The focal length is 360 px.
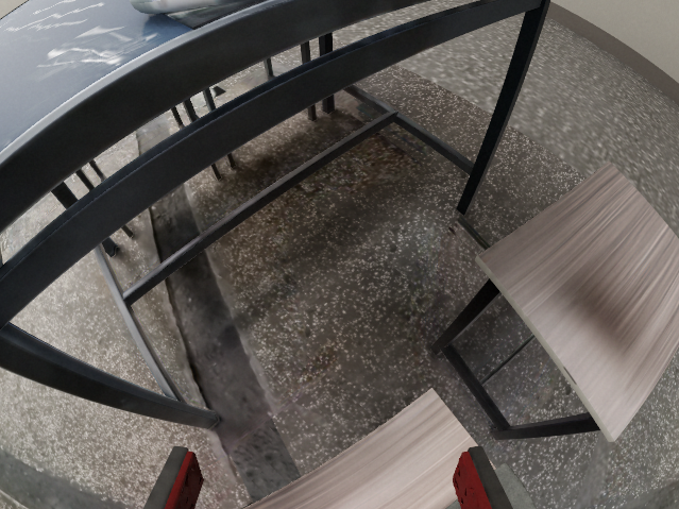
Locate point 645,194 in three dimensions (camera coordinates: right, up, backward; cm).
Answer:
(123.7, 22.7, -106.0)

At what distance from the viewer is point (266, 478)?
67.3 cm

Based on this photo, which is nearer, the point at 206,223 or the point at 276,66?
the point at 206,223

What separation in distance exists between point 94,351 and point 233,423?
1.492 ft

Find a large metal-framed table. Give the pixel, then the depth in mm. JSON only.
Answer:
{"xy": [28, 126], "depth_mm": 135}

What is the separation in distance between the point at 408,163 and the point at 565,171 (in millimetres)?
605

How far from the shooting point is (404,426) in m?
0.346

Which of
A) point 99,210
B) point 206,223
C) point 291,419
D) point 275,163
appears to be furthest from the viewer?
point 275,163

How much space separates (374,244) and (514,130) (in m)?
0.768

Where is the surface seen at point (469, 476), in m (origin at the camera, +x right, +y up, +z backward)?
(0.041, -0.069, -0.092)

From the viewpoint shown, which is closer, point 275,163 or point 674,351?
point 674,351

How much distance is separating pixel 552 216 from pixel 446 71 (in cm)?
118.2

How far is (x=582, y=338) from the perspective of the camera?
38.6 centimetres

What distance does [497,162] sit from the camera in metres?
1.112

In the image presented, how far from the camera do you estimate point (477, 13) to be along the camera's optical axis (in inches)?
13.99

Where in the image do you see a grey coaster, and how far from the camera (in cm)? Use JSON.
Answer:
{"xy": [202, 19], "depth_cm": 16.7}

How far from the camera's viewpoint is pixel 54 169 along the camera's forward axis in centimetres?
14.5

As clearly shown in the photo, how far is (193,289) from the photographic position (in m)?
0.900

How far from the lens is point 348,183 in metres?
1.066
